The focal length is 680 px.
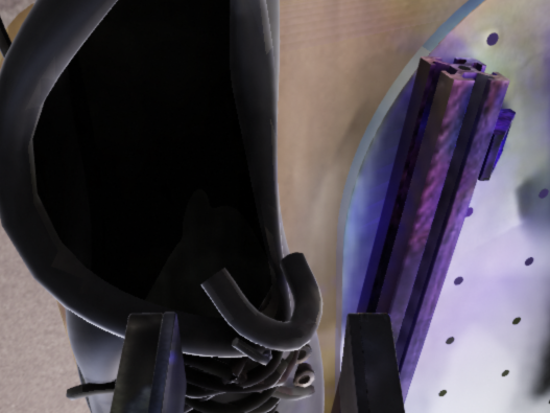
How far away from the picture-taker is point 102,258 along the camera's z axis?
22.7cm

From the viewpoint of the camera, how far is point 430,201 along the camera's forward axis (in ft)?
0.87

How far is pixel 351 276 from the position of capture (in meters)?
0.31

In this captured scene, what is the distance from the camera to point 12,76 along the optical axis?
0.14m

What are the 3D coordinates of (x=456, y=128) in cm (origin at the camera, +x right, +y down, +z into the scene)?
(6.7, -2.9, 25.1)

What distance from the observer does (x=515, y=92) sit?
11.16 inches

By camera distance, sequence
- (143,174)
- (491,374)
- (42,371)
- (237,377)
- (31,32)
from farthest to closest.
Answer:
(42,371) > (491,374) > (143,174) > (237,377) > (31,32)

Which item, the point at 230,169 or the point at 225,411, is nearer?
the point at 225,411

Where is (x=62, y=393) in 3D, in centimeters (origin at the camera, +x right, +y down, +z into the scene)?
(-47.8, 42.0, 152.3)

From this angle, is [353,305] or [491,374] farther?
[491,374]

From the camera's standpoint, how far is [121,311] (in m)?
0.17

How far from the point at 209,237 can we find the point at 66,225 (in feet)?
0.20

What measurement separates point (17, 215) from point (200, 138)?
66 mm

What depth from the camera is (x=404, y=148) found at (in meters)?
0.27

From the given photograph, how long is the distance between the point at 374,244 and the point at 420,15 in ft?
0.32

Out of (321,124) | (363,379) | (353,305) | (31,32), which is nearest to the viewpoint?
(363,379)

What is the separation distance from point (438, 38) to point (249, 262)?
111 millimetres

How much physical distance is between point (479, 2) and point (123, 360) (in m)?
0.21

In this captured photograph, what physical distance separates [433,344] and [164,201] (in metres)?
0.19

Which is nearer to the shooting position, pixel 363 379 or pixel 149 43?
pixel 363 379

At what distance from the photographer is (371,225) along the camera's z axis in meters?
0.29

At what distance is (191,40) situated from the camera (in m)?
0.20

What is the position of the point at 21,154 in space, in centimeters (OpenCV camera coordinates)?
(-6.1, -1.2, 16.3)
